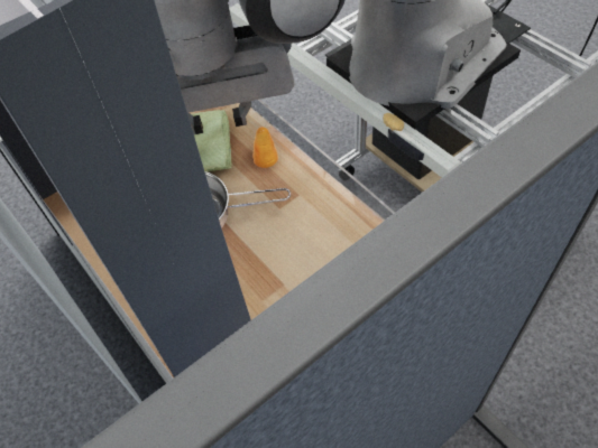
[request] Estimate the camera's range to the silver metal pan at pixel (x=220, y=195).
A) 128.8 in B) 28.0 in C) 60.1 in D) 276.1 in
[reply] B
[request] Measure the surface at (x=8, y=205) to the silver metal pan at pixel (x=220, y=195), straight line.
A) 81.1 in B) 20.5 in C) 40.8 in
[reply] C
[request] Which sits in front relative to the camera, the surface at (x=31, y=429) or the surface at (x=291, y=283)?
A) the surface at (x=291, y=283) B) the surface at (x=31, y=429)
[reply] A
